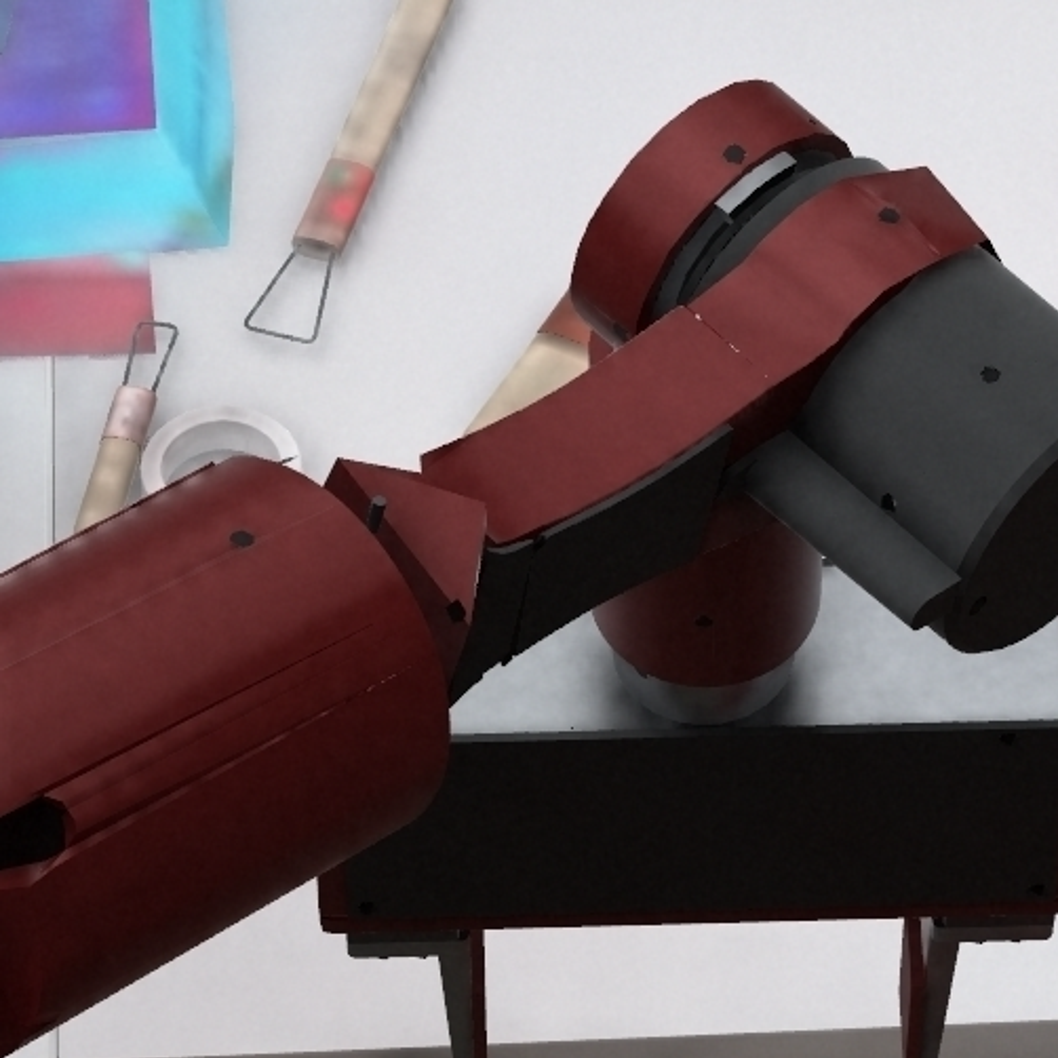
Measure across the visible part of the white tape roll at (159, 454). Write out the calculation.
Physical size ≈ 4.2 cm
Edge pixels: (143, 456), (290, 433)
Size in the image = √((290 − 143)² + (456 − 433)²) = 149 px
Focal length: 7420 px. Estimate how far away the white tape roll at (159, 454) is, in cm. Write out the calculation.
Distance from the camera = focal length × physical size ÷ size in the image = 7420 × 4.2 ÷ 149 = 209.2 cm
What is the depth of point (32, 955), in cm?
121.3
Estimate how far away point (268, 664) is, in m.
1.240
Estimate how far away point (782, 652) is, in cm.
147.7
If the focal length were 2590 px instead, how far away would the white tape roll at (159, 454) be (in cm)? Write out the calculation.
Distance from the camera = focal length × physical size ÷ size in the image = 2590 × 4.2 ÷ 149 = 73.0 cm
